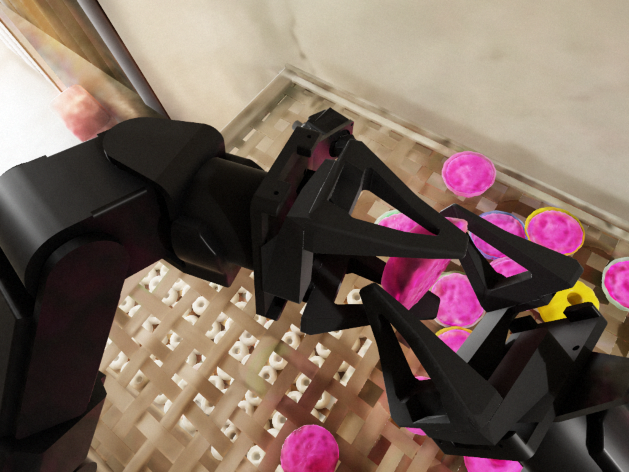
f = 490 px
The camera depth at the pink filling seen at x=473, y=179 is 61.5 centimetres.
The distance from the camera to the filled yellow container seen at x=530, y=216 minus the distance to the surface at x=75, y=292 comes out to 32.3 centimetres.
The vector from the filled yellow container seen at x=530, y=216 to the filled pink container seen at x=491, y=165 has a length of 8.5 centimetres.
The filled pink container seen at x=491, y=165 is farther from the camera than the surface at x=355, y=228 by 39.6 centimetres.
